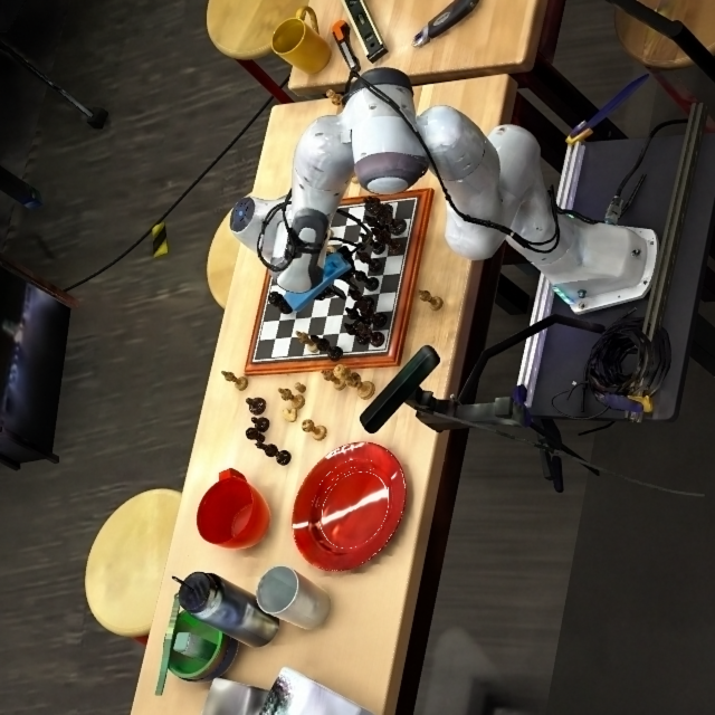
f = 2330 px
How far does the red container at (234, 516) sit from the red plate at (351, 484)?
Around 28cm.
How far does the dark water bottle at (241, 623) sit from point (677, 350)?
Around 94cm.
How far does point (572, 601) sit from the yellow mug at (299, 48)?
Around 139cm.
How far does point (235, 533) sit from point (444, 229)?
Around 72cm.
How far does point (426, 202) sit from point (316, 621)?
Around 86cm.
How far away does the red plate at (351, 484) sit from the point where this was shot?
442cm or so.
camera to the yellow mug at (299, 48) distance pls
Estimated at 484cm.
